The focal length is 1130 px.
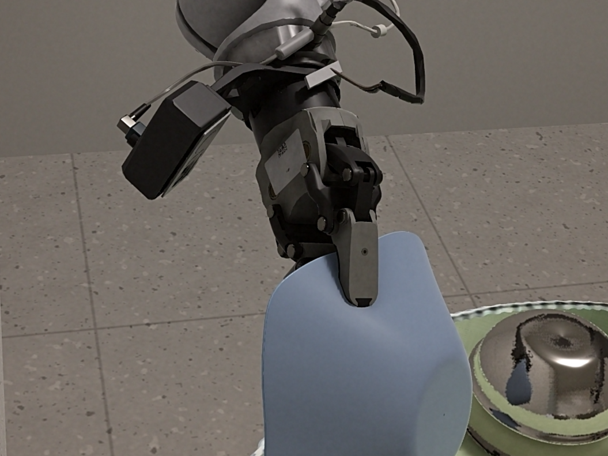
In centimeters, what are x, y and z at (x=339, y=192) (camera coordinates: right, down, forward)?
(2.1, -2.0, 65.2)

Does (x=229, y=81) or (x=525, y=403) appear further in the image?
(x=525, y=403)

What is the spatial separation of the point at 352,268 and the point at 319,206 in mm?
41

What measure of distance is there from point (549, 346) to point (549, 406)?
43 mm

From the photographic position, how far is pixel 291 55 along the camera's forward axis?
694mm

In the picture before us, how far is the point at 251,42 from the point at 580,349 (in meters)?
0.322

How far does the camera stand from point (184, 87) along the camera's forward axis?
607 mm

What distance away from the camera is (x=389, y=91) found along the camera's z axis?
0.680m

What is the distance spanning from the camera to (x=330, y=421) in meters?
0.628

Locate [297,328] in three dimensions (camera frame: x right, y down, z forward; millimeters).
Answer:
(-4, 56, 623)

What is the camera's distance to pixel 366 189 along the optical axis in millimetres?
646

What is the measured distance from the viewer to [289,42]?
2.223 feet

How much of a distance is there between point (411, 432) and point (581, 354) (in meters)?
0.213

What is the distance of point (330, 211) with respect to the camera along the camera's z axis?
0.646 m

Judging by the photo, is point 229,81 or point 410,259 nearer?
point 229,81

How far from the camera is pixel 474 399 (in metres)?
0.837

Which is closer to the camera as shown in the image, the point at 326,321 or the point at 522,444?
the point at 326,321

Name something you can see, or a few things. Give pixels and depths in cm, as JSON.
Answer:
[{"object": "steel bowl", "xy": [525, 389], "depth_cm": 79.4}, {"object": "blue square bowl", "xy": [343, 424], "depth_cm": 62.9}]
